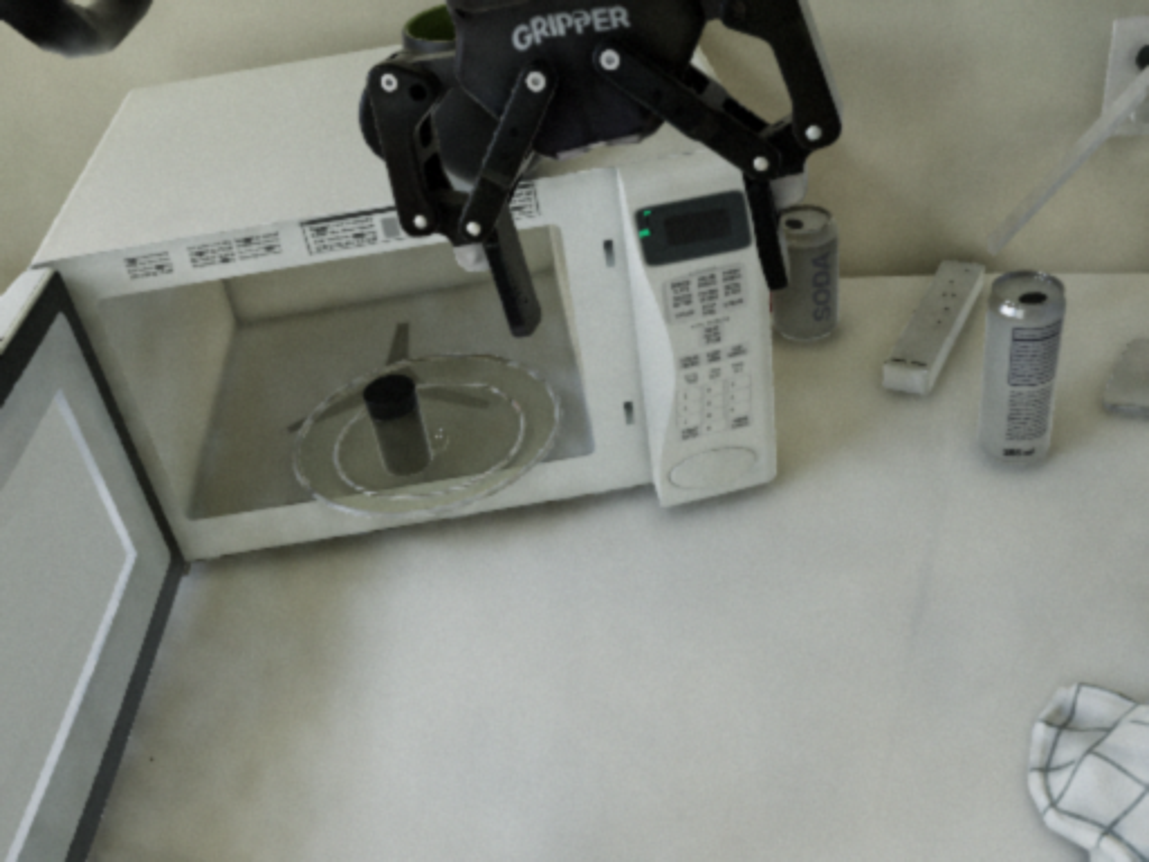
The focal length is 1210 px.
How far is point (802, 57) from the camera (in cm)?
36.8
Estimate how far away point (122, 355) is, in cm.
92.6
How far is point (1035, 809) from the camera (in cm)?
74.9
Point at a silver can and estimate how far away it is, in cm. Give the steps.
Pixel: (1028, 335)
Opposite edges: (1008, 464), (1030, 269)
Apparent span = √((1030 - 1008)² + (464 - 269)²) = 196 px
Actual span ≈ 16.2 cm
Depth = focal length × actual span / apparent span = 1210 × 16.2 / 196 = 100.0 cm
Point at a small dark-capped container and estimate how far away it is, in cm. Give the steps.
Pixel: (411, 447)
Opposite edges: (379, 448), (428, 435)
Apparent span = √((428 - 379)² + (448 - 435)²) = 51 px
Actual span ≈ 4.1 cm
Depth = focal length × actual span / apparent span = 1210 × 4.1 / 51 = 97.3 cm
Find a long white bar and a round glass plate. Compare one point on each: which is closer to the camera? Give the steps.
Long white bar: pixel (939, 304), depth ≈ 117.5 cm
Round glass plate: pixel (492, 447), depth ≈ 101.7 cm
Compare the depths: 101.7 < 117.5
Closer: round glass plate
